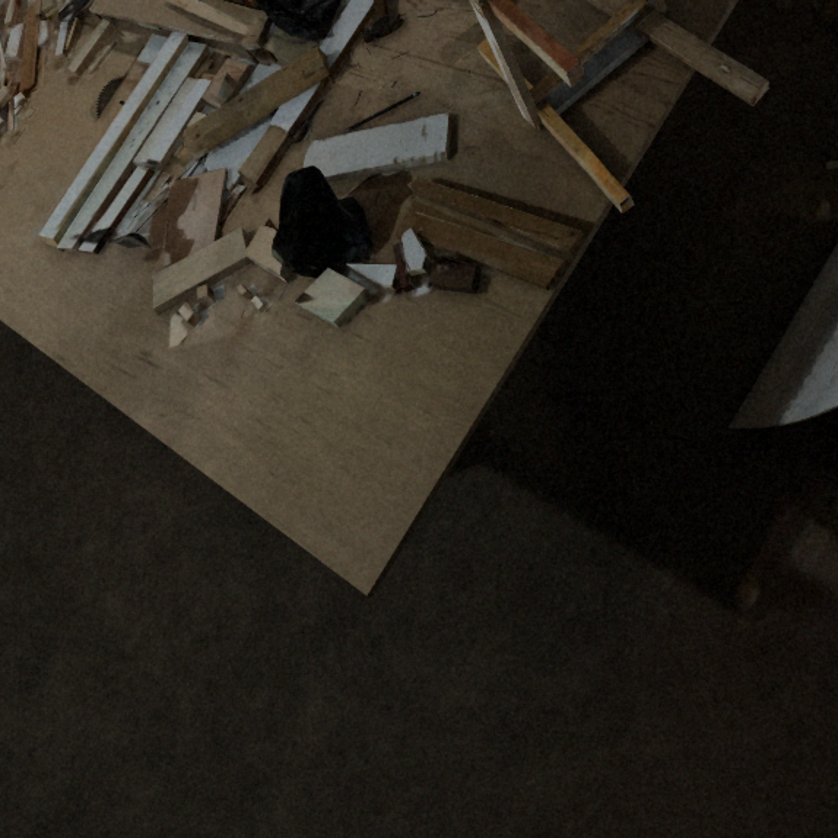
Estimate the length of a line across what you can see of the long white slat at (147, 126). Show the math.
Actual size: about 56.9 cm
Edge pixels: (68, 250), (201, 43)
Apparent size = sqrt((201 - 68)^2 + (250 - 43)^2) = 246 px
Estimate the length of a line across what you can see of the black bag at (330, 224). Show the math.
Actual size: about 17.1 cm
Edge pixels: (279, 215), (370, 232)
Apparent size = sqrt((370 - 279)^2 + (232 - 215)^2) = 93 px
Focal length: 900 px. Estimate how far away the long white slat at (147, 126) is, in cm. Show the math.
Distance from the camera = focal length * actual size / apparent size = 900 * 56.9 / 246 = 208.2 cm
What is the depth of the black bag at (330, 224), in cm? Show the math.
Distance from the camera = focal length * actual size / apparent size = 900 * 17.1 / 93 = 165.5 cm
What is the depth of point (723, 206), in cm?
224.4
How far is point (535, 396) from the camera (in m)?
2.27
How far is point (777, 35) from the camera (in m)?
2.35
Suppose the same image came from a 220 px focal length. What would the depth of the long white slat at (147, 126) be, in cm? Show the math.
Distance from the camera = focal length * actual size / apparent size = 220 * 56.9 / 246 = 50.9 cm
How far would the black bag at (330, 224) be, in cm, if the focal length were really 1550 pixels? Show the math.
Distance from the camera = focal length * actual size / apparent size = 1550 * 17.1 / 93 = 285.0 cm
